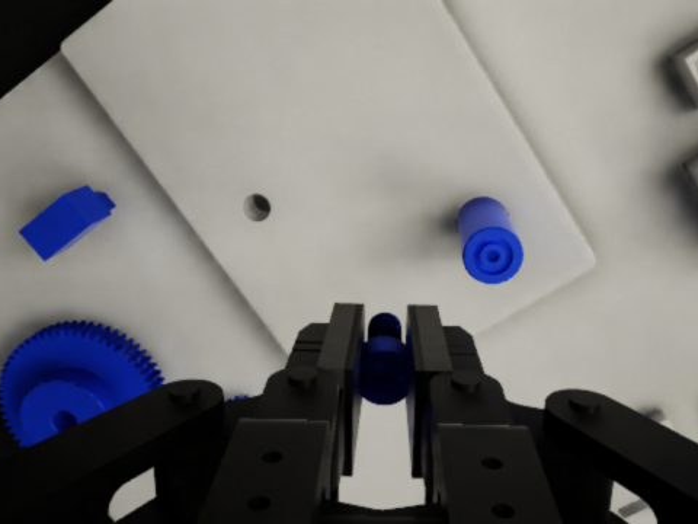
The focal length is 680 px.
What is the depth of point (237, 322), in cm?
24.8
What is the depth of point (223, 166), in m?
0.217
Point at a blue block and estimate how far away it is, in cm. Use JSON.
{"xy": [50, 229], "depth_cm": 21.5}
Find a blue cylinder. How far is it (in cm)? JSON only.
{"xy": [487, 265], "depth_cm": 18.2}
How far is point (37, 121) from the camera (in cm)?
23.1
